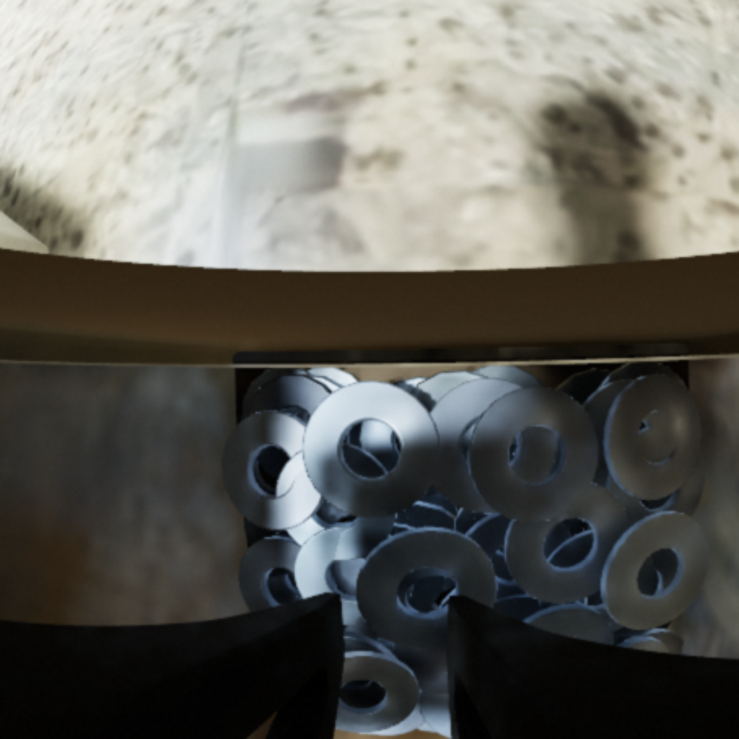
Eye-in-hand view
camera to the silver metal hardware at (427, 627) distance pls

2.5 inches

how far is the silver metal hardware at (427, 627) from point (679, 627) in real life

2.4 inches

Distance of point (212, 588) relative to point (581, 394)?

3.4 inches

